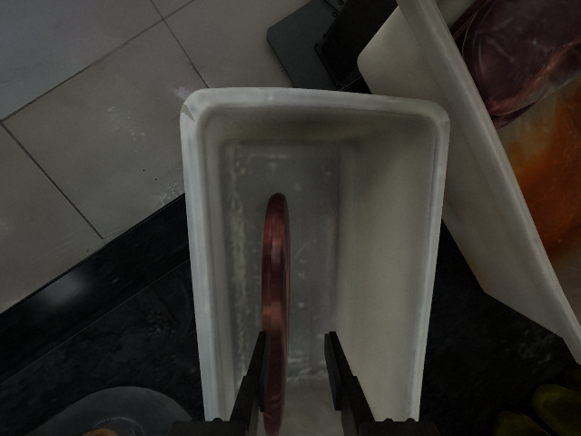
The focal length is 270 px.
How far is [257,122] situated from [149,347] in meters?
0.283

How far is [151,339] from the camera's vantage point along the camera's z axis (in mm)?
305

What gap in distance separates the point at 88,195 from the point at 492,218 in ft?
4.301

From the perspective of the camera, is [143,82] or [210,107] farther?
[143,82]

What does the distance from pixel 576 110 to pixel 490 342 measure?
31.8 cm

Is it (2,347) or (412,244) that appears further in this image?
(2,347)

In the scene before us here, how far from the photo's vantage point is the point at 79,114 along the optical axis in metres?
1.031

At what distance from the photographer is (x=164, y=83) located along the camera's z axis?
1.057 metres

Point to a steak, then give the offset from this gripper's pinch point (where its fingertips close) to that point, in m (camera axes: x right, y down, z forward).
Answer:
(276, 241), offset (-0.015, -0.062, 0.031)

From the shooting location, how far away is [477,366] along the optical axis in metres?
0.379

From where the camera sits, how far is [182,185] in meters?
1.125

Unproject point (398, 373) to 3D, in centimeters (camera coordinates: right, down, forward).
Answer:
(9.6, 13.8, 23.5)

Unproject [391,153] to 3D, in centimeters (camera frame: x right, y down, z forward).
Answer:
(8.8, -5.6, 23.0)

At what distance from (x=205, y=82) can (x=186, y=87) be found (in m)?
0.079

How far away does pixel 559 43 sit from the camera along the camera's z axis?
209 millimetres

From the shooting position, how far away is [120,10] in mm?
999

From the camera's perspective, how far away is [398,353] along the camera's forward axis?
235 mm

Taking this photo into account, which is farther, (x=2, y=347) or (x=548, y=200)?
(x=548, y=200)
